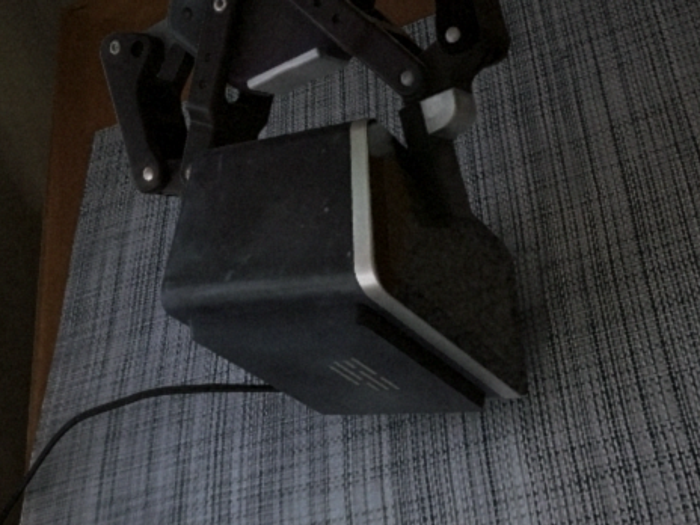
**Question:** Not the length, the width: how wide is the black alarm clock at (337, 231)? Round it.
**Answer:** 12 centimetres.

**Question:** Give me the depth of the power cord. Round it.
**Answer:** 49 centimetres.

